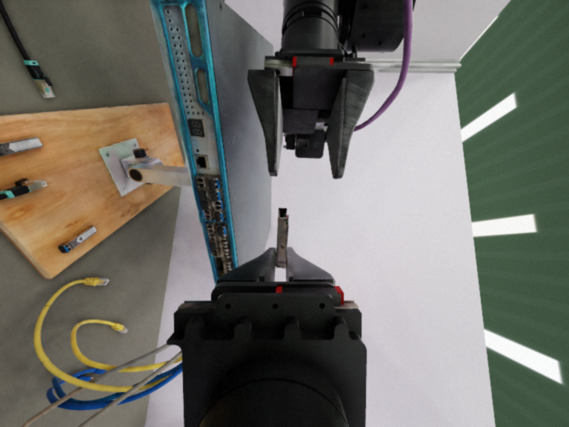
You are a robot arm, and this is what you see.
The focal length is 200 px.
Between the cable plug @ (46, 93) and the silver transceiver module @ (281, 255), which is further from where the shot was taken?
the cable plug

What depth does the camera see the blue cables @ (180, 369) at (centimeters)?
26.8 centimeters

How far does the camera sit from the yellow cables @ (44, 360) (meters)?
0.243 meters

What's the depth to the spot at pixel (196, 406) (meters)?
0.080 meters

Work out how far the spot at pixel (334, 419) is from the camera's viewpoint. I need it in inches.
2.5 inches

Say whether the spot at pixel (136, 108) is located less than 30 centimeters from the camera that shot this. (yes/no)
no

